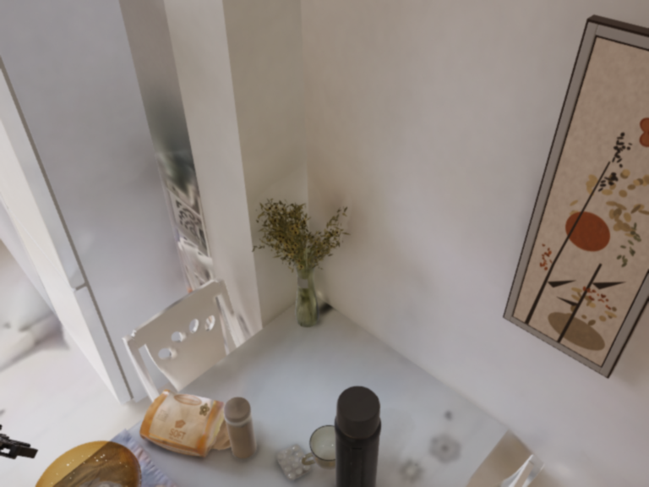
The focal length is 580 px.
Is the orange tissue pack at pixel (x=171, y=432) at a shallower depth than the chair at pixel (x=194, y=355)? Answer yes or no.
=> Yes.
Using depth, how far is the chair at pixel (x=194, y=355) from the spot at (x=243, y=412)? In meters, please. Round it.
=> About 0.5 meters, straight-line.
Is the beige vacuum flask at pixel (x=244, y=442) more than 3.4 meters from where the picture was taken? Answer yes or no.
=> No.
